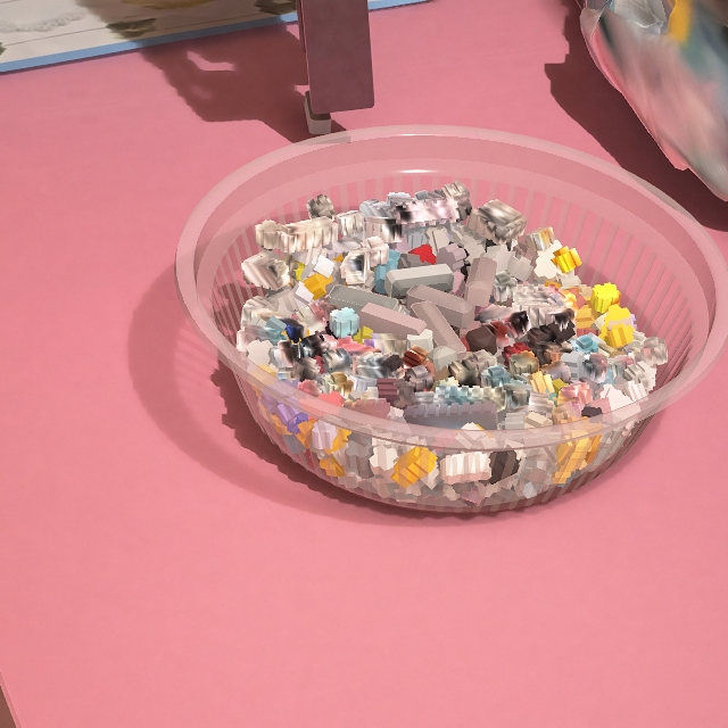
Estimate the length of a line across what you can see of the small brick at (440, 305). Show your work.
Actual size ~ 2.1 cm
Endpoints: (406, 294), (474, 317)
Apparent size = sqrt((474 - 406)**2 + (317 - 294)**2) = 72 px
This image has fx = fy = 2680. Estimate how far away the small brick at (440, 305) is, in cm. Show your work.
Depth = focal length * actual size / apparent size = 2680 * 2.1 / 72 = 78.2 cm
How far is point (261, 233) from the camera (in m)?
0.79
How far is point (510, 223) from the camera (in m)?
0.81
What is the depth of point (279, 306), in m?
0.78
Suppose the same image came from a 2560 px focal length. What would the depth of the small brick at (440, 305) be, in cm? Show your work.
Depth = focal length * actual size / apparent size = 2560 * 2.1 / 72 = 74.7 cm
